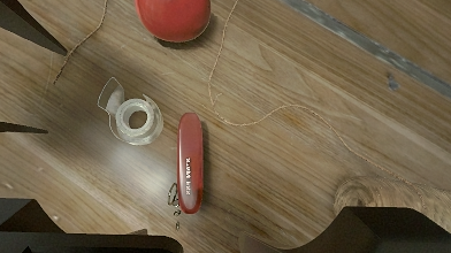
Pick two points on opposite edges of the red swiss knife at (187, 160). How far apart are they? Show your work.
Physical size ≈ 10.7 cm
Opposite edges: (183, 212), (192, 112)
Size in pixels = √((192 - 183)² + (212 - 112)²) = 100 px
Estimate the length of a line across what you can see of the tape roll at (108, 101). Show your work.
Physical size ≈ 8.3 cm
Opposite edges: (99, 97), (160, 133)
Size in pixels = √((160 - 99)² + (133 - 97)²) = 71 px
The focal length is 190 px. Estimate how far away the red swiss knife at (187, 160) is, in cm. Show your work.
Distance = focal length × physical size / size in pixels = 190 × 10.7 / 100 = 20.3 cm
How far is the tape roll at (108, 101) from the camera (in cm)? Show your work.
Distance = focal length × physical size / size in pixels = 190 × 8.3 / 71 = 22.2 cm
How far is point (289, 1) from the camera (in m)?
0.262
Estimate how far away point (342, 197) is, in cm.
21.8
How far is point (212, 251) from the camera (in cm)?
22.5
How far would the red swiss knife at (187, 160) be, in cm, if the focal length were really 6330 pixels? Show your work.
Distance = focal length × physical size / size in pixels = 6330 × 10.7 / 100 = 677.3 cm
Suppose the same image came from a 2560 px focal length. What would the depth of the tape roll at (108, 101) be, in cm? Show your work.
Distance = focal length × physical size / size in pixels = 2560 × 8.3 / 71 = 299.3 cm
